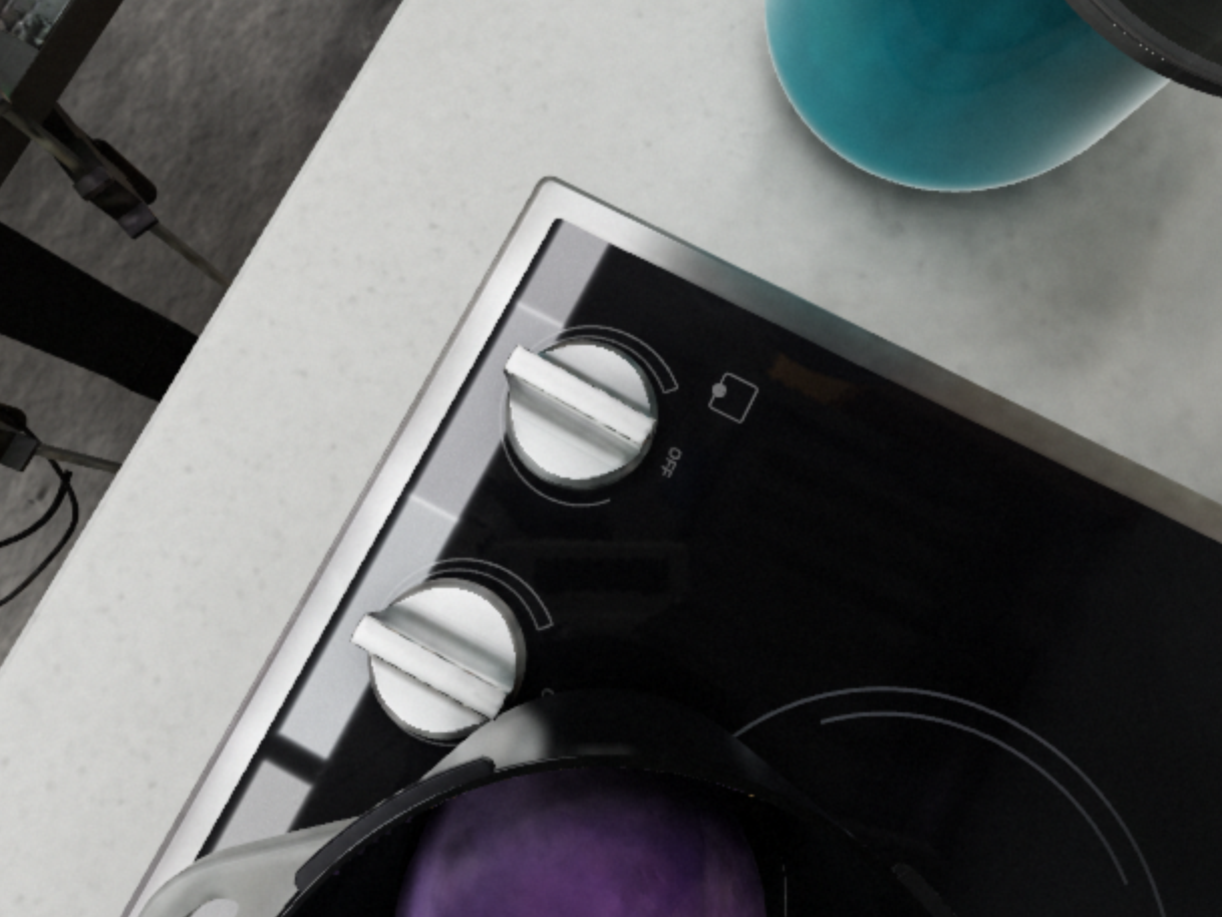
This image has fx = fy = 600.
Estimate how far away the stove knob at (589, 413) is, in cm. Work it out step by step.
True span ≈ 4.1 cm
Edge pixels: (505, 417), (658, 411)
Span in pixels = √((658 − 505)² + (417 − 411)²) = 153 px
Distance = focal length × true span / span in pixels = 600 × 4.1 / 153 = 16.1 cm
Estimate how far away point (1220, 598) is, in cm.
16.1
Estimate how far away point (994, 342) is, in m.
0.173
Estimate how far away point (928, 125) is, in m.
0.145
